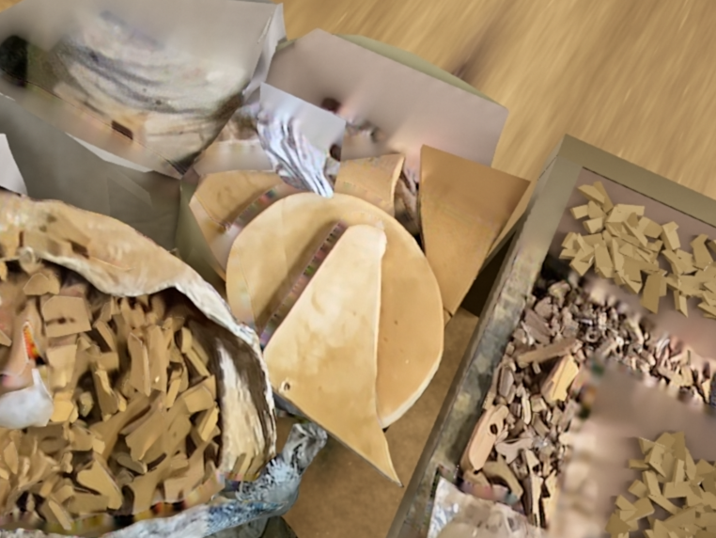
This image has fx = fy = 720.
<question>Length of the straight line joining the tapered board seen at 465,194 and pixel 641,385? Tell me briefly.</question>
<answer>About 0.254 m apart.</answer>
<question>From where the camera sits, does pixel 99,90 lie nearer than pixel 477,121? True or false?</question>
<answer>True.</answer>
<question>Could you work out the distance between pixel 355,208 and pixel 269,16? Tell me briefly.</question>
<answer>About 0.244 m apart.</answer>
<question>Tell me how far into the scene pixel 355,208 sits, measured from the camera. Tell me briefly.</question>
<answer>0.743 m.</answer>
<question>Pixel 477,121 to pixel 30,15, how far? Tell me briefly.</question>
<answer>Somewhere around 0.511 m.</answer>
